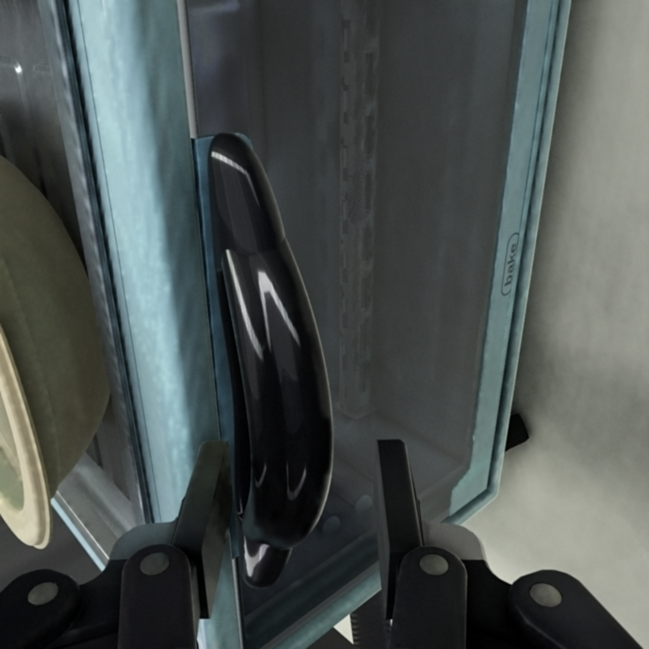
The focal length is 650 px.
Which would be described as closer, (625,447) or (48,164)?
(48,164)

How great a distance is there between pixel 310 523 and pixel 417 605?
62 mm

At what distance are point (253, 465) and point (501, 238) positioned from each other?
145 mm

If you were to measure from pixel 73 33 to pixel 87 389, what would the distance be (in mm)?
101

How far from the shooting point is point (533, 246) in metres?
0.268

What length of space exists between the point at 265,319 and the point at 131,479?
89mm

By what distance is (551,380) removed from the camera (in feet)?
1.054

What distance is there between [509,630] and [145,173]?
11.6cm

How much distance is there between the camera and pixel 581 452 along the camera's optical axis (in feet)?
1.055

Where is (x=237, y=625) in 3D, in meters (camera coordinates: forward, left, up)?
(0.220, 0.030, -0.102)

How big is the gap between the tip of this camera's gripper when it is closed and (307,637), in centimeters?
12.4

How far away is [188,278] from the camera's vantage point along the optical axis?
0.159 m

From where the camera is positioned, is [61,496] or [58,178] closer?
[58,178]

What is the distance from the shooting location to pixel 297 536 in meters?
0.173

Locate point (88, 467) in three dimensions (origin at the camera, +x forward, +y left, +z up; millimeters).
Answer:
(280, 102, -62)

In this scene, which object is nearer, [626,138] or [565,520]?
[626,138]

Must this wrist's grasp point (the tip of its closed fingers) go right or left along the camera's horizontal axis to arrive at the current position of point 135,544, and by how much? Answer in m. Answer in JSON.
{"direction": "left", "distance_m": 0.032}

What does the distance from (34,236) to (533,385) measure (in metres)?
0.246

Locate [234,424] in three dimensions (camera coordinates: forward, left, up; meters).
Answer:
(0.174, 0.024, -0.027)

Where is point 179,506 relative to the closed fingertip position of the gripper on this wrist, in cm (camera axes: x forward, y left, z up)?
(2.4, 3.7, -1.6)

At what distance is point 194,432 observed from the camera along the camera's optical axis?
17.8 cm

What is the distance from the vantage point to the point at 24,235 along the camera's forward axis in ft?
0.594

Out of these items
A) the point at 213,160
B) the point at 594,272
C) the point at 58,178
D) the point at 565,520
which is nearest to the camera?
the point at 213,160

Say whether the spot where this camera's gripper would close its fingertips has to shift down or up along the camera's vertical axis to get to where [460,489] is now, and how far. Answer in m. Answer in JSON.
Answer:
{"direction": "down", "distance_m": 0.040}

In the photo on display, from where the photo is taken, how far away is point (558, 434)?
1.078 feet

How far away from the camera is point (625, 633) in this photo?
0.341ft

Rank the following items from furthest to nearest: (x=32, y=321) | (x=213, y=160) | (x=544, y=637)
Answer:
(x=32, y=321) → (x=213, y=160) → (x=544, y=637)
